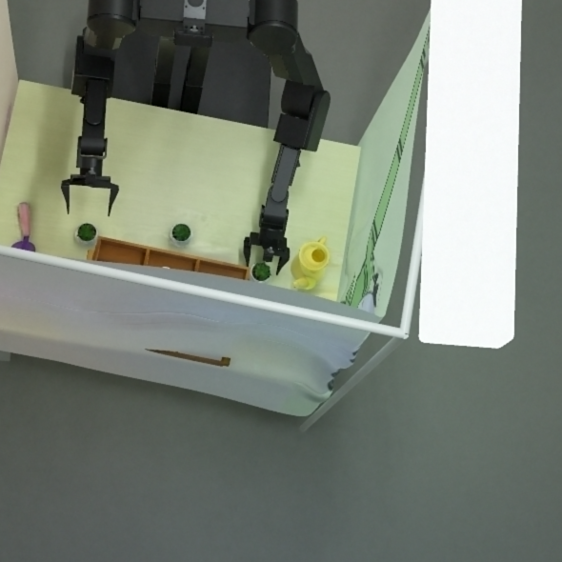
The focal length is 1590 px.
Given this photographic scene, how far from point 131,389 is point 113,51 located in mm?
1272

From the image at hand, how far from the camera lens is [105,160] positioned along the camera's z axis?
14.496 feet

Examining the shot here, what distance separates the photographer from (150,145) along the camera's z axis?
174.91 inches

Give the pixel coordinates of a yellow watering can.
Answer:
(309, 264)

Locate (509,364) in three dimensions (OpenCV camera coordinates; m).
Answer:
(0.748, 0.273, 5.197)

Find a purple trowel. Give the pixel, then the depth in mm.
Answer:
(26, 220), 4328 mm

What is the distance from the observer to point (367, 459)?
16.651 feet

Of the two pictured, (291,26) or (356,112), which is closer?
(291,26)

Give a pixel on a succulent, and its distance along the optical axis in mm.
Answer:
(86, 237), 4326 mm

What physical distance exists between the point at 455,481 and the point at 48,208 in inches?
64.52

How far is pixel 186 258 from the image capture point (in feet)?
13.128

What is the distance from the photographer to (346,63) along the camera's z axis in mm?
5353

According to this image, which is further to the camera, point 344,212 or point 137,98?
point 137,98

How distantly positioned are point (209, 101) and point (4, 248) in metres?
1.765

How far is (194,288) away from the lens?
133.43 inches

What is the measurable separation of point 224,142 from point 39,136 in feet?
1.692

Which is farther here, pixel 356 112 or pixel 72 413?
pixel 356 112

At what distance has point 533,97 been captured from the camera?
5.407 metres

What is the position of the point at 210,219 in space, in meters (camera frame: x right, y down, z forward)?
(-0.198, -0.171, 4.418)

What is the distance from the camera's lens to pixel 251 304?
3397 mm
